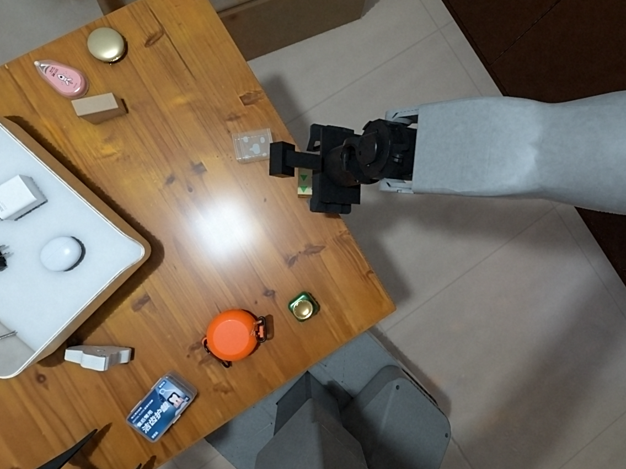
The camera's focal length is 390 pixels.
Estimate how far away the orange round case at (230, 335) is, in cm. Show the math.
True size ≈ 8.7 cm
Edge pixels: (208, 354), (253, 318)
Apparent size = √((253 - 208)² + (354 - 318)²) = 58 px
Distance = focal length × true size / apparent size = 390 × 8.7 / 58 = 58.5 cm
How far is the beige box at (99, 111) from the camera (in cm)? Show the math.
True size ≈ 4.6 cm
Edge pixels: (96, 95), (102, 122)
Apparent size = √((102 - 96)² + (122 - 95)²) = 28 px
Distance = focal length × true size / apparent size = 390 × 4.6 / 28 = 64.1 cm
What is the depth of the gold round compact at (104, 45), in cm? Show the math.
True size ≈ 5.6 cm
Edge pixels: (93, 57), (118, 32)
Apparent size = √((118 - 93)² + (57 - 32)²) = 35 px
Distance = focal length × true size / apparent size = 390 × 5.6 / 35 = 62.4 cm
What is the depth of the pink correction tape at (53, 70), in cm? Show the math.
True size ≈ 4.3 cm
Edge pixels: (54, 89), (66, 65)
Apparent size = √((66 - 54)² + (89 - 65)²) = 27 px
Distance = focal length × true size / apparent size = 390 × 4.3 / 27 = 62.1 cm
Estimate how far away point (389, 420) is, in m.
0.930
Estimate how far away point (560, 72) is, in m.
1.149
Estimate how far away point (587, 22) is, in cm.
99.0
